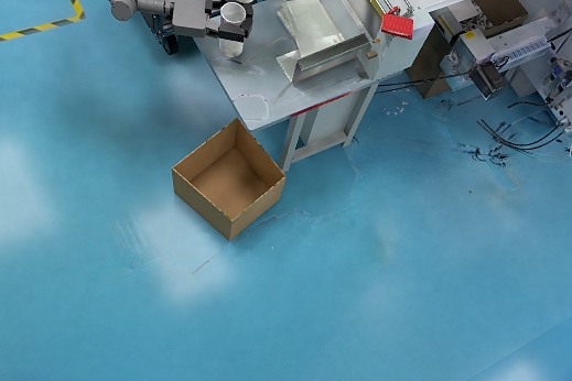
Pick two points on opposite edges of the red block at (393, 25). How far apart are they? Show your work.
Real span ≈ 11.0 cm
Endpoints: (382, 23), (413, 29)
Apparent span = √((413 - 382)² + (29 - 23)²) = 32 px
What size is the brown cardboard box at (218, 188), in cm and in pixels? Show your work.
Real span ≈ 41.1 cm
Endpoints: (193, 210), (265, 150)
Apparent span = √((265 - 193)² + (210 - 150)²) = 94 px
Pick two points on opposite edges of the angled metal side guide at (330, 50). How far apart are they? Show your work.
Real span ≈ 32.9 cm
Endpoints: (284, 70), (366, 36)
Apparent span = √((366 - 284)² + (70 - 36)²) = 89 px
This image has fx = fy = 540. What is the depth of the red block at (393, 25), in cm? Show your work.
Depth = focal length · real span / apparent span = 540 · 11.0 / 32 = 185.6 cm
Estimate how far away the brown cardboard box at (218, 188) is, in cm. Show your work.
Depth = focal length · real span / apparent span = 540 · 41.1 / 94 = 236.1 cm
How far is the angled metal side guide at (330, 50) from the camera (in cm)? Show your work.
Depth = focal length · real span / apparent span = 540 · 32.9 / 89 = 199.6 cm
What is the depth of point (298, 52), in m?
2.106
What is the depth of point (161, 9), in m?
1.861
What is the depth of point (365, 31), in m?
2.044
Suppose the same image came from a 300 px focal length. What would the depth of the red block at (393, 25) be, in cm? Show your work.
Depth = focal length · real span / apparent span = 300 · 11.0 / 32 = 103.1 cm
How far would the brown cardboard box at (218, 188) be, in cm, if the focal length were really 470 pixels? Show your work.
Depth = focal length · real span / apparent span = 470 · 41.1 / 94 = 205.5 cm
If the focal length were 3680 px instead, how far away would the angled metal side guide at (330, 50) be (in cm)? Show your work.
Depth = focal length · real span / apparent span = 3680 · 32.9 / 89 = 1360.4 cm
